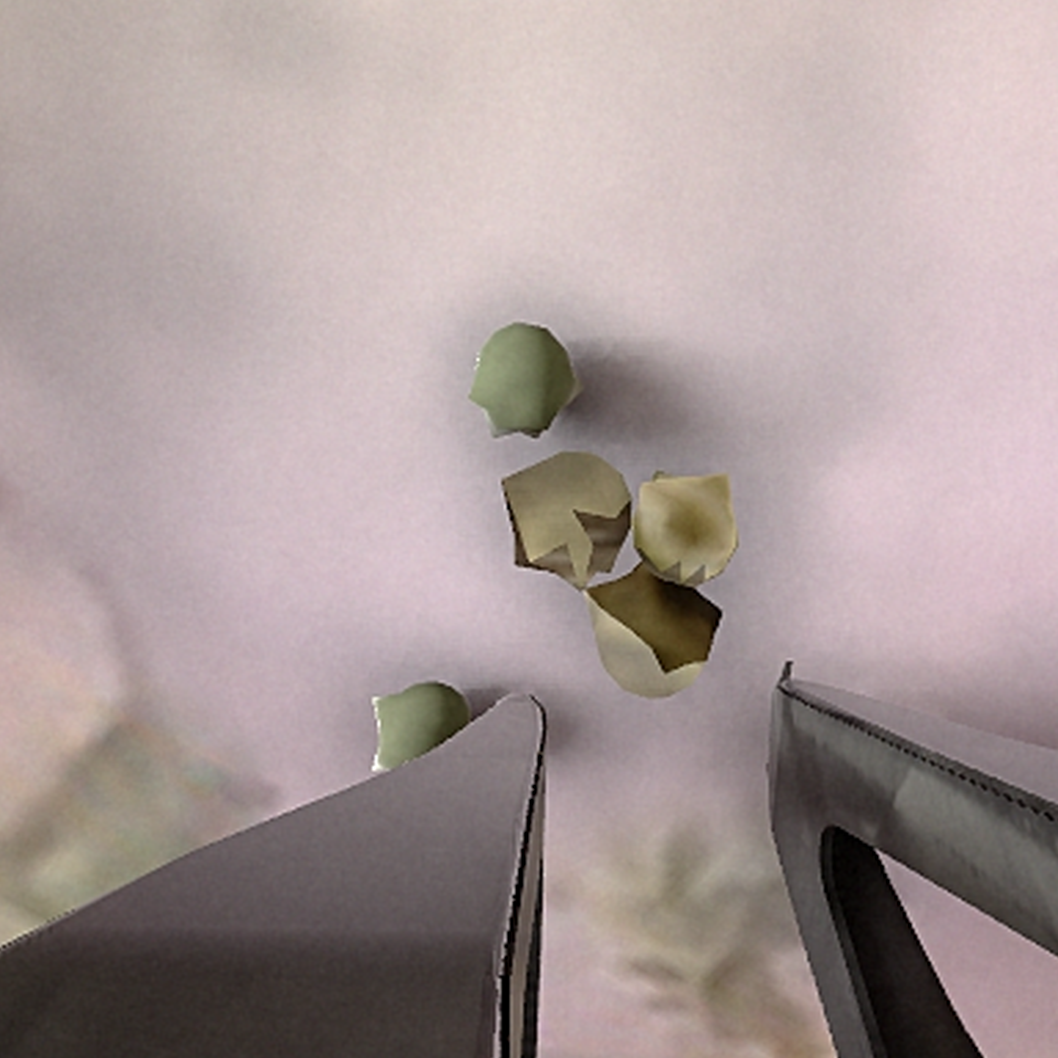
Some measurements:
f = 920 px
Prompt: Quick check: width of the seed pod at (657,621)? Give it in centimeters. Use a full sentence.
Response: A gripper closing on the seed pod at (657,621) needs an opening of about 1.6 centimeters.

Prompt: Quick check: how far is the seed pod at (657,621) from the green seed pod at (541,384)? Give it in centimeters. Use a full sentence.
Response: In the real scene, the seed pod at (657,621) and the green seed pod at (541,384) are separated by 3.0 centimeters, point to point.

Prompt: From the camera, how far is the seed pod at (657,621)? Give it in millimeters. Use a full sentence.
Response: Along the camera's viewing axis, the seed pod at (657,621) is 104 millimeters out.

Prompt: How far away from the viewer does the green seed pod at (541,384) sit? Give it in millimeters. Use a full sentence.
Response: The green seed pod at (541,384) sits 96 millimeters from the camera.

